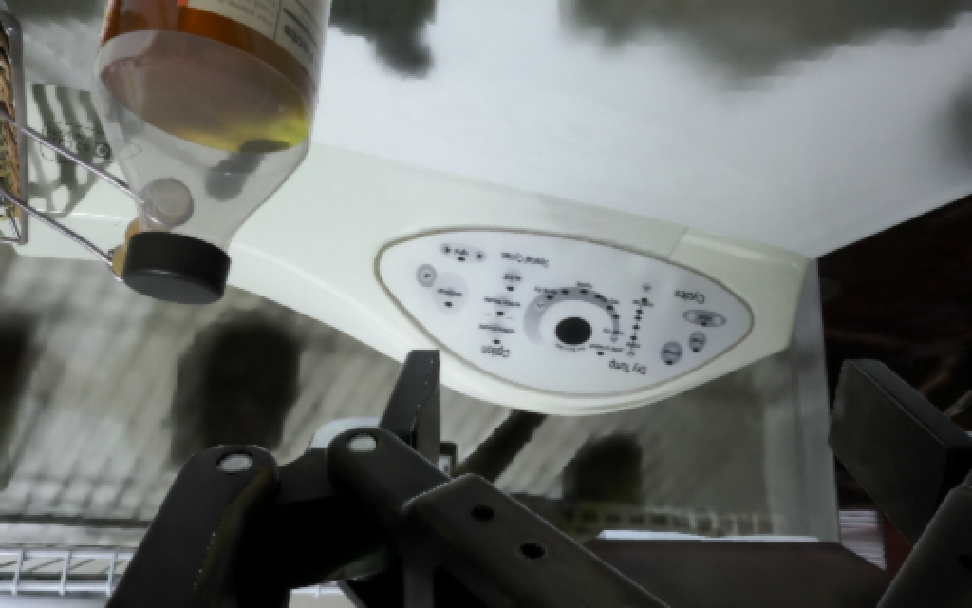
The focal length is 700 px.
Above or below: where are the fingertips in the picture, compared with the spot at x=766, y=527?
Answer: Above.
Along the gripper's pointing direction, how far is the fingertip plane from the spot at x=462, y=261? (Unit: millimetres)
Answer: 386 millimetres.
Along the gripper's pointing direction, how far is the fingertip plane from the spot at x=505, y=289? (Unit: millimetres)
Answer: 394 millimetres.
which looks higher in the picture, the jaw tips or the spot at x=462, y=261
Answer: The spot at x=462, y=261.
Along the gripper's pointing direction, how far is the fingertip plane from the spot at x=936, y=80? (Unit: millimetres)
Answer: 280 millimetres.
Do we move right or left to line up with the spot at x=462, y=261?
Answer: Left.
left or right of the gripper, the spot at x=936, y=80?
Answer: Right.
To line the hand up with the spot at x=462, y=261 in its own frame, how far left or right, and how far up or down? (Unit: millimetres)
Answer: Left by 67 millimetres, down by 91 millimetres.
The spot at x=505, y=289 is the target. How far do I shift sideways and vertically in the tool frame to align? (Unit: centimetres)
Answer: Left by 3.2 centimetres, down by 11.8 centimetres.
